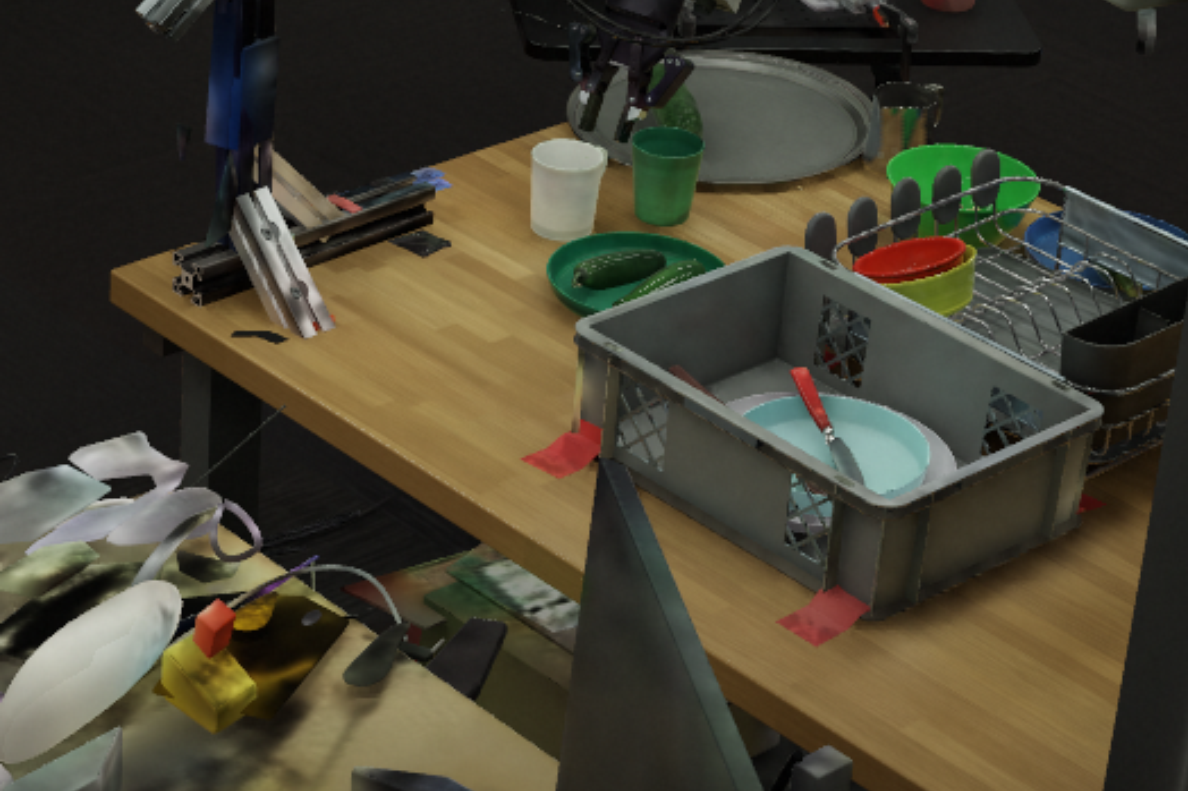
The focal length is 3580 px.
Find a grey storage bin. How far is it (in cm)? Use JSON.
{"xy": [1012, 511], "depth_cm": 313.0}
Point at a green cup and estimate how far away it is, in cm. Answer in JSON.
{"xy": [676, 164], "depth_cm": 362.8}
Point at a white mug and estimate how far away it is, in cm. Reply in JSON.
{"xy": [574, 175], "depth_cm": 357.9}
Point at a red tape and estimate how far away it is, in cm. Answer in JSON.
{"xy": [830, 606], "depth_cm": 304.4}
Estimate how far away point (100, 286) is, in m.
5.051
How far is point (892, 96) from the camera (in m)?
3.844
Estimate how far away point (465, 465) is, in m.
3.208
